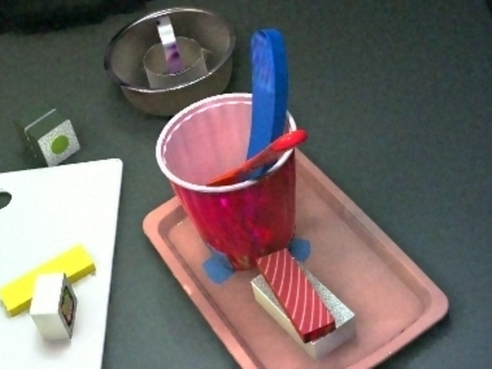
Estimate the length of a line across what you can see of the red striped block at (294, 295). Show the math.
Physical span ~ 2.5 cm
Edge pixels: (280, 304), (311, 285)
Span in pixels = sqrt((311 - 280)**2 + (304 - 285)**2) = 36 px
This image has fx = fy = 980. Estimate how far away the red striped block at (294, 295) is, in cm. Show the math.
Depth = focal length * physical span / span in pixels = 980 * 2.5 / 36 = 68.1 cm
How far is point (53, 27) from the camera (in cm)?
103.1
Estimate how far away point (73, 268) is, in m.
0.761
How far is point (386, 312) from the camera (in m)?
0.683
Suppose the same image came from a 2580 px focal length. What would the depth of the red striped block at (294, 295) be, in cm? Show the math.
Depth = focal length * physical span / span in pixels = 2580 * 2.5 / 36 = 179.2 cm
